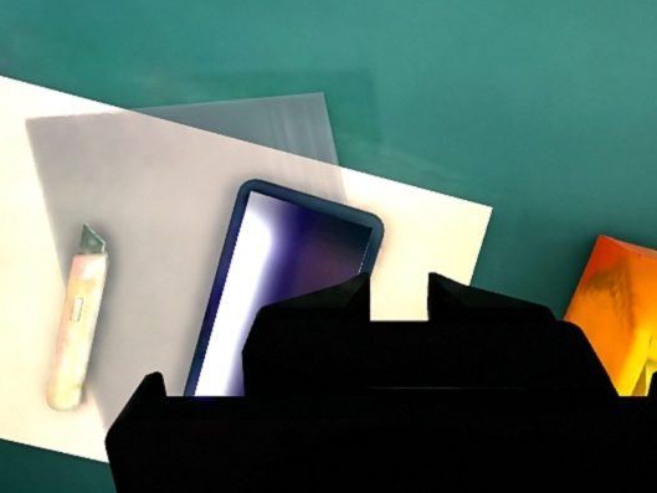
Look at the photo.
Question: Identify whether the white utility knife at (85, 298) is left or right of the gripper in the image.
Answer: left

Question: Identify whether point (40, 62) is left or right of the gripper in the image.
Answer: left

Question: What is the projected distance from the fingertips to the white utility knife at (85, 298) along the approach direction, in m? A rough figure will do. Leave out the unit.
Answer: 0.09

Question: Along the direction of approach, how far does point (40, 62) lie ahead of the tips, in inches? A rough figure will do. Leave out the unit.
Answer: 5

